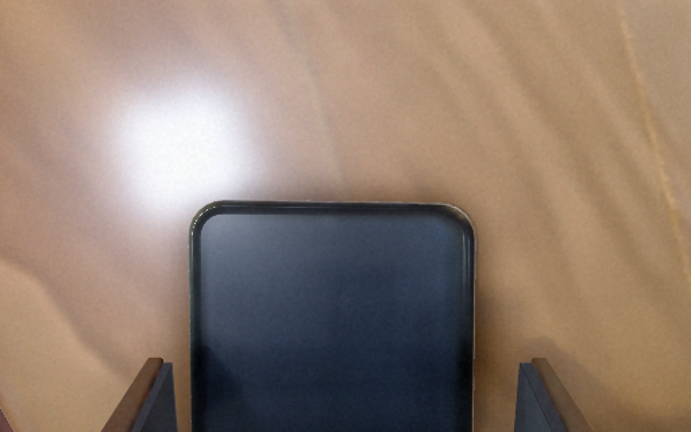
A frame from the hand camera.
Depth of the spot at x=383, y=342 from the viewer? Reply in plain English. About 205 millimetres from the camera.
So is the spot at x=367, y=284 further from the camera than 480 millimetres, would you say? Nope.
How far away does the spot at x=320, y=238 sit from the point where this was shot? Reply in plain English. Roughly 204 millimetres.
